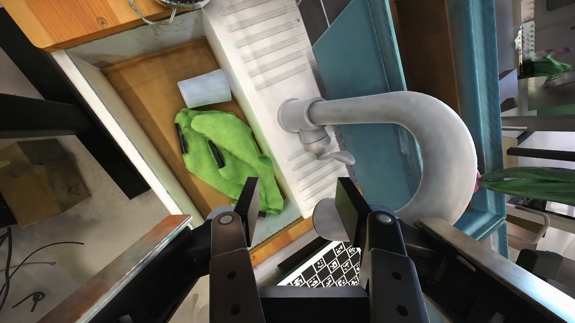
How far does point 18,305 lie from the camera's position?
650 millimetres

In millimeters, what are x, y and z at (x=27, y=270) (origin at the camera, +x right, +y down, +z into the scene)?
(-880, 370, 642)

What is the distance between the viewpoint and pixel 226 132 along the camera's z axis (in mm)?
292

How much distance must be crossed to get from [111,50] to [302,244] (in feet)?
1.206

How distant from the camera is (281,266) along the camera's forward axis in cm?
29.3

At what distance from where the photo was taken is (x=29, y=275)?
25.44 inches

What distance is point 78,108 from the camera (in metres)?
0.588

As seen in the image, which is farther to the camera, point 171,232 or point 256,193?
point 256,193

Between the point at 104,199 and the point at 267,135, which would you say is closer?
the point at 267,135

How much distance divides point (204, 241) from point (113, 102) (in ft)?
0.889

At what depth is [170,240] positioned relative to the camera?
0.068 meters

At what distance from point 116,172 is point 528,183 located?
0.921 m

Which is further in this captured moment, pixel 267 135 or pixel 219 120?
pixel 219 120

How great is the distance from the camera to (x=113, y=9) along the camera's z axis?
0.192 metres

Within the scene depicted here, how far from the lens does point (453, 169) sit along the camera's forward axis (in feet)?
0.275

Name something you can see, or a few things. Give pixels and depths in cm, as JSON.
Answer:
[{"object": "gray faucet", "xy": [447, 151], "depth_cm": 8.6}, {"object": "green towel", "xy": [233, 146], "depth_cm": 29.4}, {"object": "silver pot", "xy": [180, 6], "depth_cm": 19.6}, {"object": "red radish", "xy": [533, 186], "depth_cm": 14.5}, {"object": "tap lever", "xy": [318, 151], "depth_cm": 23.9}, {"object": "brown cardboard box", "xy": [38, 183], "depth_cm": 51.6}]

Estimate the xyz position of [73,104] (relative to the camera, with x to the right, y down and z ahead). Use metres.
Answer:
(-0.657, -0.177, 0.582)

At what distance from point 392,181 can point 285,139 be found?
149 mm
